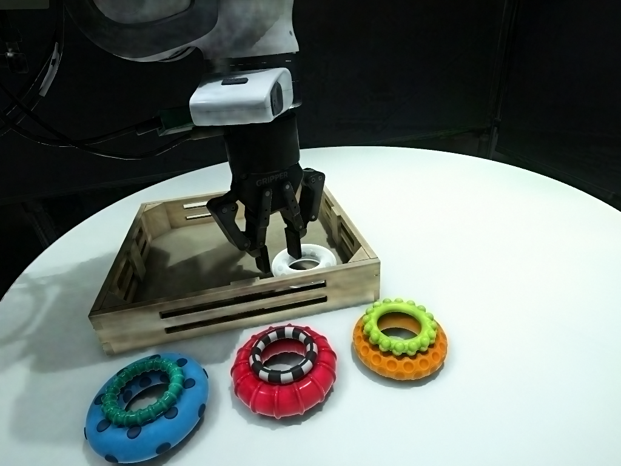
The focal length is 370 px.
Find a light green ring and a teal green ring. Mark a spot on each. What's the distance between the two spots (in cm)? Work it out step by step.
Light green ring: pixel (370, 326), depth ≈ 33.7 cm
Teal green ring: pixel (156, 364), depth ≈ 32.0 cm
Gap in the image plane ≈ 19.2 cm
Depth gap = 33.7 − 32.0 = 1.7 cm
Straight-line distance = √(gap in the image plane² + depth gap²) = √(19.2² + 1.7²) = 19.3 cm
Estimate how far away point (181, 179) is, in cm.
85.3
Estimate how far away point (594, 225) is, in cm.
53.5
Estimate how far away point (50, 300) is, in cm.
47.3
